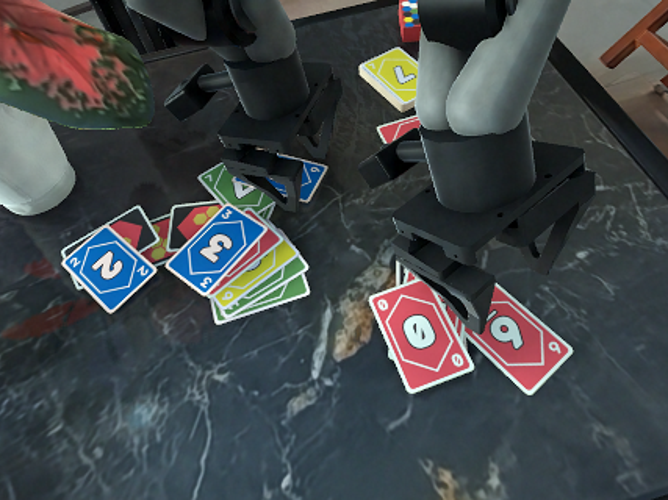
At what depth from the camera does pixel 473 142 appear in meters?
0.227

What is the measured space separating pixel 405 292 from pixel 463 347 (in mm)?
64

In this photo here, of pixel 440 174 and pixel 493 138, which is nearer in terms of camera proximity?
pixel 493 138

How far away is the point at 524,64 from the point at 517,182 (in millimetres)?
61

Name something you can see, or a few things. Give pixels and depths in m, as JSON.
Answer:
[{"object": "red card", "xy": [427, 328], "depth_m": 0.365}, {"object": "blue card", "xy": [229, 246], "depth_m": 0.414}]

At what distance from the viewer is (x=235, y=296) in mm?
392

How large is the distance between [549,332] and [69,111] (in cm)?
37.8

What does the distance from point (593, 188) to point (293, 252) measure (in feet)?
0.794

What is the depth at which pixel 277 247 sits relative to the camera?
41.5 centimetres

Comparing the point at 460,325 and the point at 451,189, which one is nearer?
the point at 451,189

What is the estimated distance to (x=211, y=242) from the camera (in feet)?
1.369

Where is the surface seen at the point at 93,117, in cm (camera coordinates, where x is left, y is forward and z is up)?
(15.1, 27.8, 8.3)

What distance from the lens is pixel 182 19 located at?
0.826 ft

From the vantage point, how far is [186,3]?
0.246 m

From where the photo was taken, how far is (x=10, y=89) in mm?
249

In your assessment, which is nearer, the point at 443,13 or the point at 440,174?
the point at 443,13

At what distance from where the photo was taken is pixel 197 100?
383mm

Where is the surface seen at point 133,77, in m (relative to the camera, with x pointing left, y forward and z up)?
(0.142, 0.315, 0.123)
